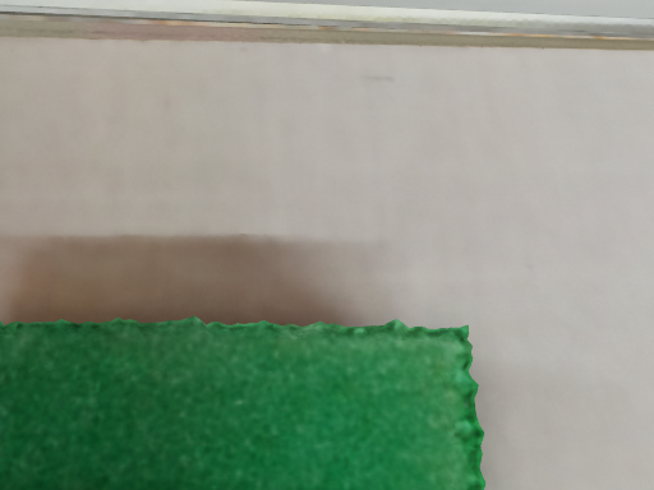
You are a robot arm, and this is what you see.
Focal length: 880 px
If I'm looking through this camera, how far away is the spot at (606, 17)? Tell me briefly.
Along the camera's viewing axis, the spot at (606, 17) is 0.335m out.
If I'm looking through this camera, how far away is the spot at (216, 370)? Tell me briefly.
Along the camera's viewing axis, the spot at (216, 370) is 0.107m out.
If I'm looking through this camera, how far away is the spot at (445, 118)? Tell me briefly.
Along the camera's viewing axis, the spot at (445, 118) is 0.170m out.
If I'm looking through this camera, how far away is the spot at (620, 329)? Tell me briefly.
Along the camera's viewing axis, the spot at (620, 329) is 0.151m out.
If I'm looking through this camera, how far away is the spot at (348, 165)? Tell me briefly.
Along the camera's viewing axis, the spot at (348, 165) is 0.161m out.
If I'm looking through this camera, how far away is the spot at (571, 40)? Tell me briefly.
Along the camera's viewing axis, the spot at (571, 40) is 0.279m out.
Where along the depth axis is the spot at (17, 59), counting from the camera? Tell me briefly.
The spot at (17, 59) appears at a camera distance of 0.165m.
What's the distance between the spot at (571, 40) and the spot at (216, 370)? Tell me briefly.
As the crow flies, the spot at (571, 40) to the spot at (216, 370) is 0.209m.
